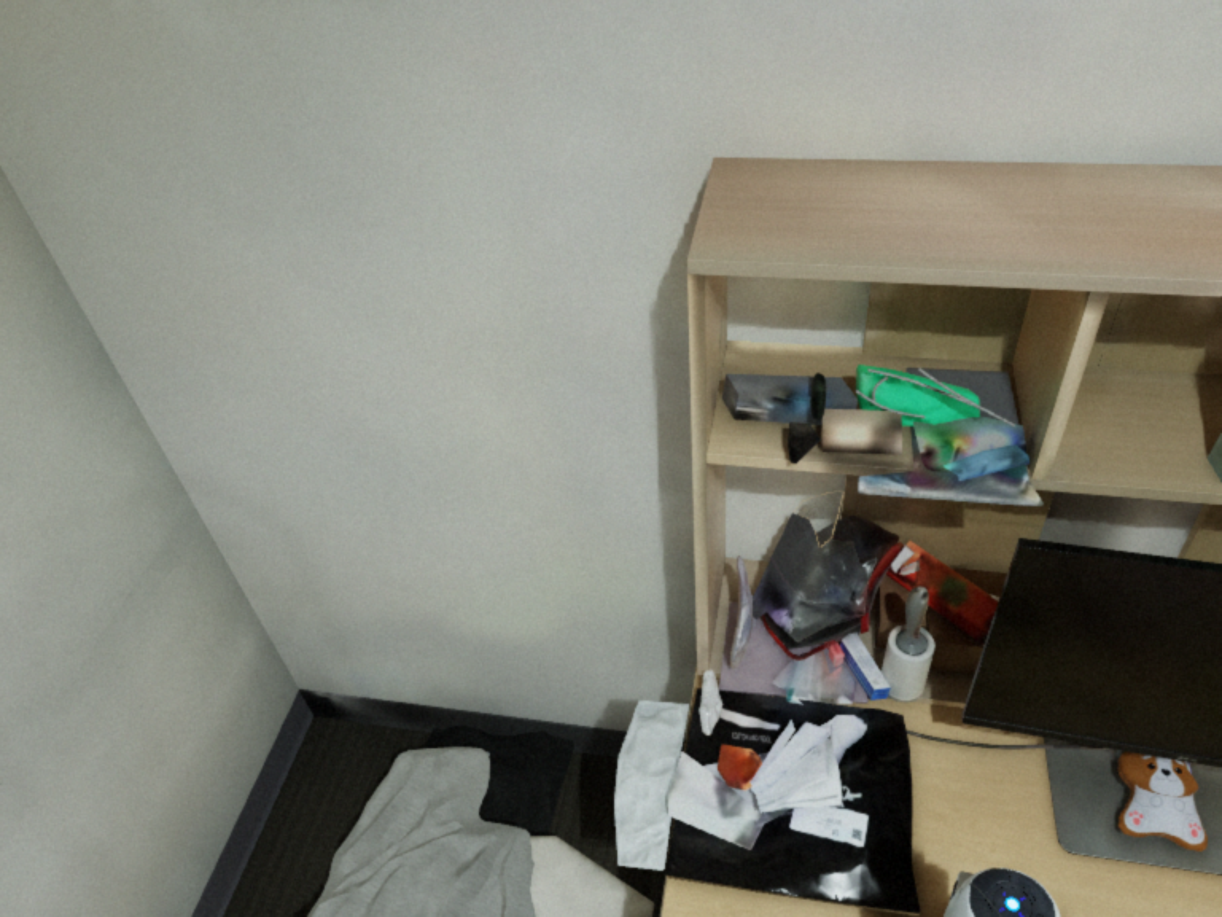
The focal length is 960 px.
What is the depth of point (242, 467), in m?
1.78
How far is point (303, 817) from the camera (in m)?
2.23
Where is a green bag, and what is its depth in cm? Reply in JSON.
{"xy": [874, 392], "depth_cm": 115.2}
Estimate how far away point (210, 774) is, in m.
2.01
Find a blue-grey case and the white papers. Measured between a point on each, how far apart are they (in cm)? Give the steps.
Blue-grey case: pixel (774, 403), depth: about 120.3 cm
White papers: pixel (790, 771), depth: about 130.8 cm
Gap across the image: about 49.9 cm
Depth gap = 130.8 - 120.3 = 10.5 cm
Total distance = sqrt(gap across the image^2 + depth gap^2) = sqrt(49.9^2 + 10.5^2) = 51.0 cm
